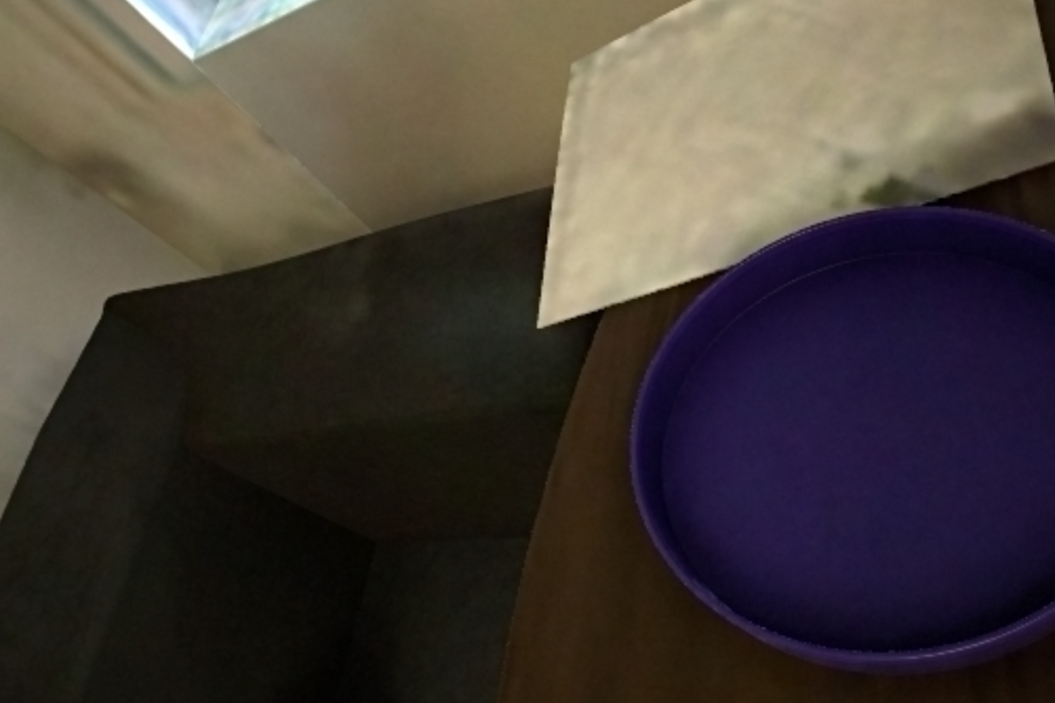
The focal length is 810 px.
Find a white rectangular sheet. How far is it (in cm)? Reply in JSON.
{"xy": [763, 137], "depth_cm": 21.1}
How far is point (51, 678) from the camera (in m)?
0.823
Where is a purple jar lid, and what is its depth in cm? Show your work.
Location: (881, 478)
Edges: (794, 656), (1012, 219)
Size in pixels = sqrt((1012 - 794)^2 + (656 - 219)^2) = 488 px
True size: about 9.4 cm
Distance from the camera = focal length * true size / size in pixels = 810 * 9.4 / 488 = 15.6 cm
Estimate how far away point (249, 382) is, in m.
0.913
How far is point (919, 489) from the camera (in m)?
0.151
